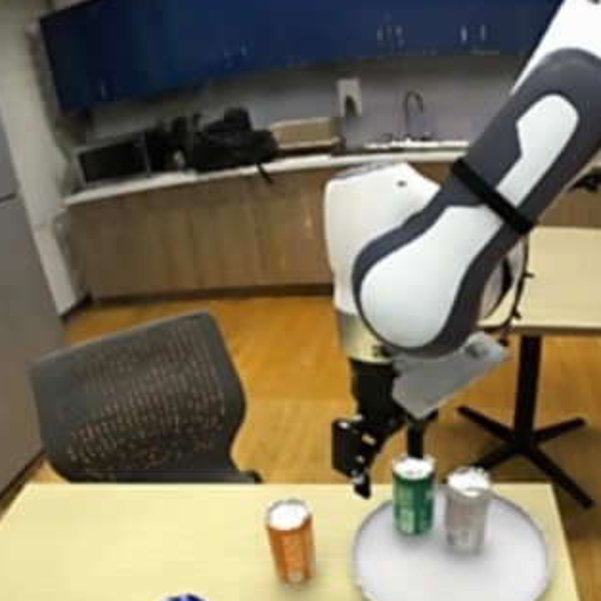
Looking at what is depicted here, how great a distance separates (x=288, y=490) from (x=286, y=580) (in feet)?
0.647

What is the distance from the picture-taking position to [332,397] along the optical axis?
8.169 ft

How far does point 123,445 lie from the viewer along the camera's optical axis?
1.227m

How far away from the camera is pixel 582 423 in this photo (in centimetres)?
207.2

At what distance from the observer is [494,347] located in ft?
1.813

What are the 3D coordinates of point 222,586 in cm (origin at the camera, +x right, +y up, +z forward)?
(-9.8, -36.6, 68.1)

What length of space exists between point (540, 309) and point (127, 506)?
3.562 feet

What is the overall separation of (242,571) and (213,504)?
15.6cm

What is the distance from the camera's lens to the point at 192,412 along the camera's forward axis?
1252 mm

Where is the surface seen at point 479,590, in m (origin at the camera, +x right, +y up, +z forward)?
(0.228, -0.337, 0.624)

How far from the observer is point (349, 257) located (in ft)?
1.689

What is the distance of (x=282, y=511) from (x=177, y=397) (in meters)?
0.626

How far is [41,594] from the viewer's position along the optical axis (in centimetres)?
68.8

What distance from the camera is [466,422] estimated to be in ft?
7.250
